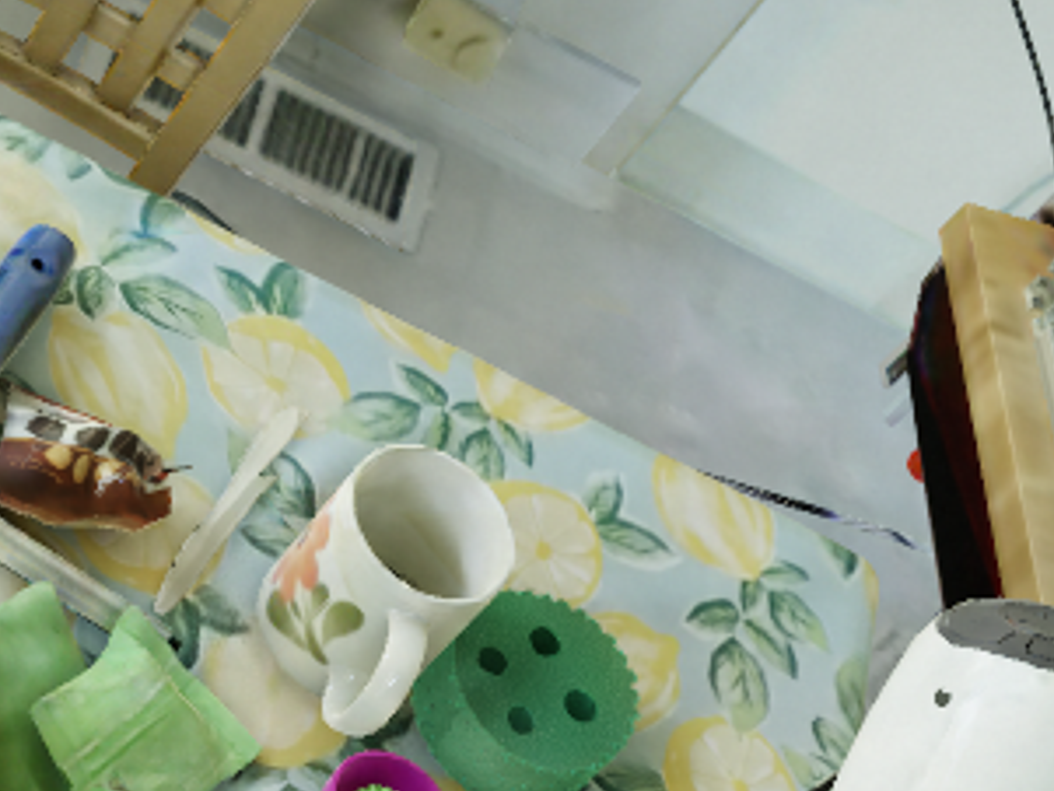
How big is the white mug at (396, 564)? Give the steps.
Actual size: about 12.5 cm
Opposite edges: (295, 682), (475, 474)
Size in the image = sqrt((475 - 295)^2 + (682 - 474)^2) = 275 px
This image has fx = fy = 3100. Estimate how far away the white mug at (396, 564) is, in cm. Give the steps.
Distance from the camera = focal length * actual size / size in the image = 3100 * 12.5 / 275 = 140.9 cm
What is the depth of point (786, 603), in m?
1.562
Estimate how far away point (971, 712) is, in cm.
102.5
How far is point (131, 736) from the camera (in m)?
1.334
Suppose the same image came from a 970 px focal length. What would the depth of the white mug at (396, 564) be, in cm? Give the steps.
Distance from the camera = focal length * actual size / size in the image = 970 * 12.5 / 275 = 44.1 cm
